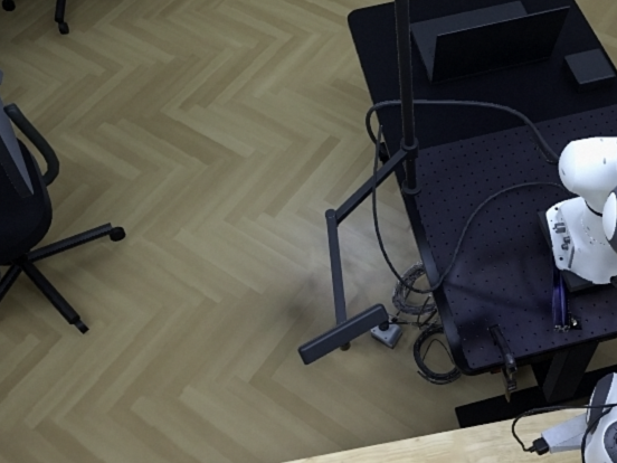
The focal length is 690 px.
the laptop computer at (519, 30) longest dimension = 0.41 m
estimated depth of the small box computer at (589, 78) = 1.87 m
